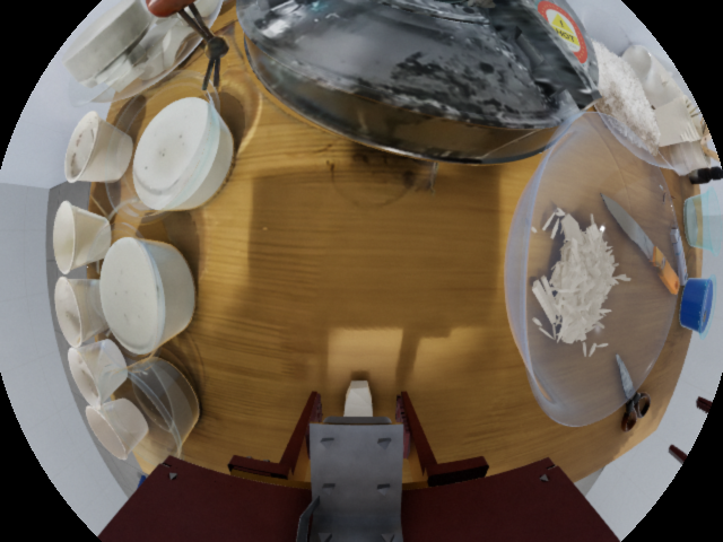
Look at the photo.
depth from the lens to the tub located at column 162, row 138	5.0 in.
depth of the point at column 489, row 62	3.3 in.
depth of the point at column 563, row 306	6.0 in.
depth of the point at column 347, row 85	3.3 in.
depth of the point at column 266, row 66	3.8 in.
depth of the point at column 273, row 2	3.1 in.
